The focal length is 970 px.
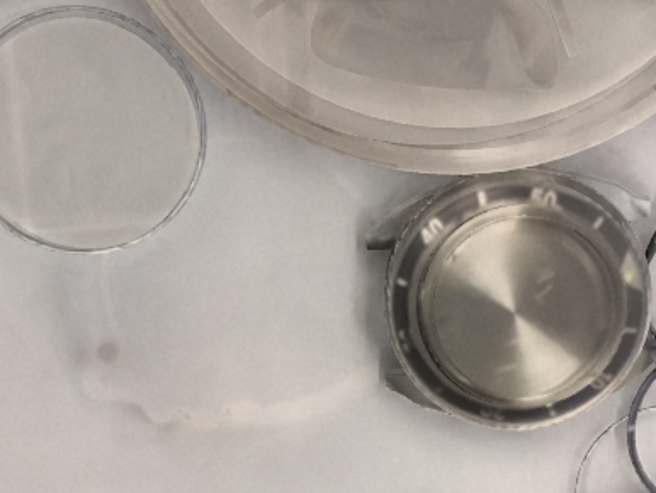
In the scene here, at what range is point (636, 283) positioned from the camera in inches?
5.19

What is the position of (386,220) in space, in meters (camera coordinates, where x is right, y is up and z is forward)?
(0.009, 0.004, 0.141)

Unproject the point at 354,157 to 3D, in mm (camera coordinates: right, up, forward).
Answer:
(4, 12, 129)

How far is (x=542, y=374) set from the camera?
13.4cm

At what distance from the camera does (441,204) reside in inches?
5.26

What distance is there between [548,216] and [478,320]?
1.8 centimetres

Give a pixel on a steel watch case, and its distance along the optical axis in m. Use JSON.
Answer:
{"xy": [471, 300], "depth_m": 0.134}

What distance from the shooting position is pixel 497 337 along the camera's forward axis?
0.441 feet

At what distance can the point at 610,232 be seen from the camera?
0.131 m

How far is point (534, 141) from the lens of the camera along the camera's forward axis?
4.98 inches

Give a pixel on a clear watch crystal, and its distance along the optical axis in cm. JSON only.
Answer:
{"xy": [114, 113], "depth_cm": 14.6}

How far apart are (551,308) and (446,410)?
0.022 metres

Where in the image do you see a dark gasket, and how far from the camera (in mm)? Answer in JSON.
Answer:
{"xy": [644, 385], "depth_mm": 142}

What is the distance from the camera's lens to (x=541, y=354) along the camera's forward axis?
13.4 centimetres

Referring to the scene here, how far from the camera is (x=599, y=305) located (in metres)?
0.132
